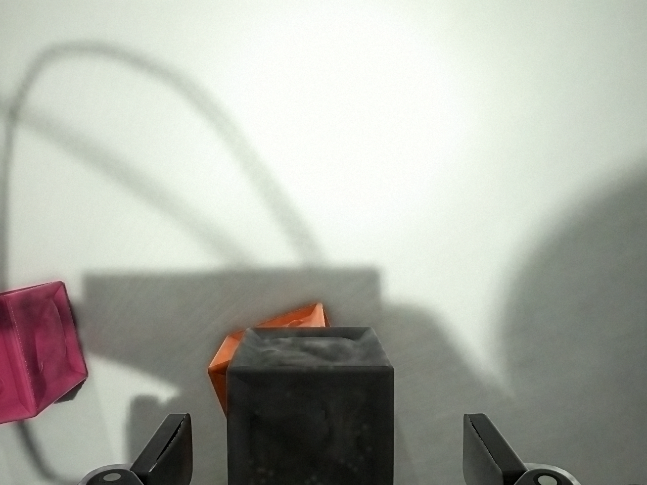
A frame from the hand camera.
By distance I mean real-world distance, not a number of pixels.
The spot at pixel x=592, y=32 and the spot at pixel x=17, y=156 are 30.0 cm apart.
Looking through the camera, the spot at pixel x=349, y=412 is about 16.7 cm away.
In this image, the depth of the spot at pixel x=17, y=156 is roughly 26.2 cm.
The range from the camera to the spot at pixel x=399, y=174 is 26.7 cm.
